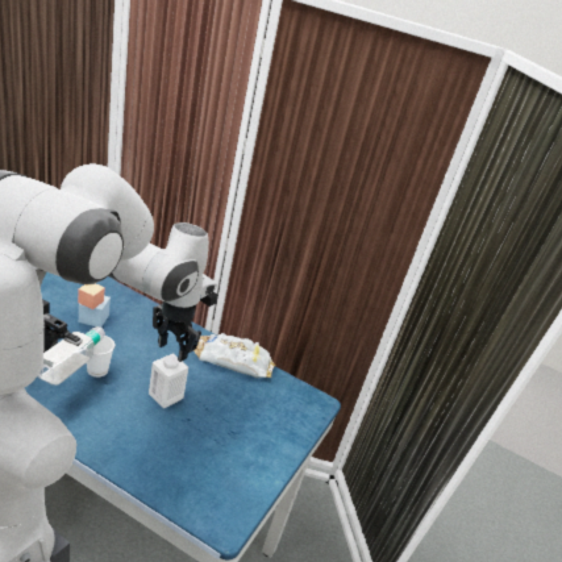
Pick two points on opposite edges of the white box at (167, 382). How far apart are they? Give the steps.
True span ≈ 8.7 cm
Edges: (150, 379), (185, 385)
Span in pixels = √((185 − 150)² + (385 − 379)²) = 36 px
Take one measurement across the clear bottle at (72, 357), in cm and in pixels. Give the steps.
True span ≈ 7.4 cm
Edges: (60, 341), (80, 367)
Span in pixels = √((80 − 60)² + (367 − 341)²) = 33 px
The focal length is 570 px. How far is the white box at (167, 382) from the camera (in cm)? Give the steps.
Depth = focal length × true span / span in pixels = 570 × 8.7 / 36 = 137.8 cm
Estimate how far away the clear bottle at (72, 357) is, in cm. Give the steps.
Depth = focal length × true span / span in pixels = 570 × 7.4 / 33 = 127.8 cm
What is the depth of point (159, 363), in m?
1.407
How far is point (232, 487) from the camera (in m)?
1.299
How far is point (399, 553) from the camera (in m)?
1.793
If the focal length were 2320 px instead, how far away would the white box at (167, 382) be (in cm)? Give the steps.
Depth = focal length × true span / span in pixels = 2320 × 8.7 / 36 = 560.7 cm
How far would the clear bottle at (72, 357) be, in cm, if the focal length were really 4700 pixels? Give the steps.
Depth = focal length × true span / span in pixels = 4700 × 7.4 / 33 = 1053.9 cm
